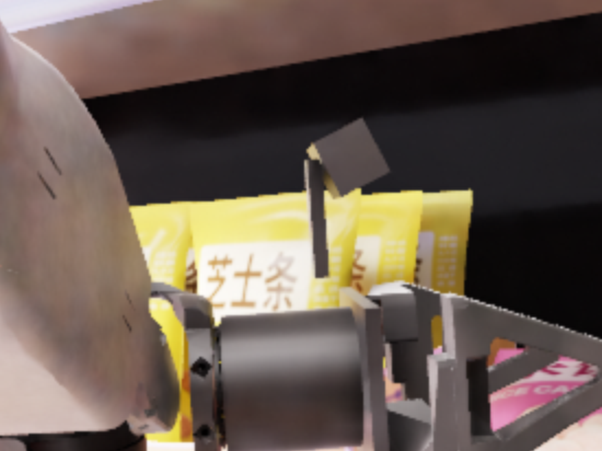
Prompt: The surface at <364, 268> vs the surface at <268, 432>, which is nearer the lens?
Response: surface at <268, 432>

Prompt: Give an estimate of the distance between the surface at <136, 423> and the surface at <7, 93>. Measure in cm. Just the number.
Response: 15.8

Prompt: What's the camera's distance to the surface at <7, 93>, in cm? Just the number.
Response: 26.1

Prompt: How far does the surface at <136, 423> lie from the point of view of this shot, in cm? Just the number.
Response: 37.4

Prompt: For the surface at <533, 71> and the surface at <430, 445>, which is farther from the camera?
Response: surface at <533, 71>

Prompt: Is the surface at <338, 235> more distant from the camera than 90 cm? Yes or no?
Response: no

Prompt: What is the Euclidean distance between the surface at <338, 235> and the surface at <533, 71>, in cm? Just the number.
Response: 33.3

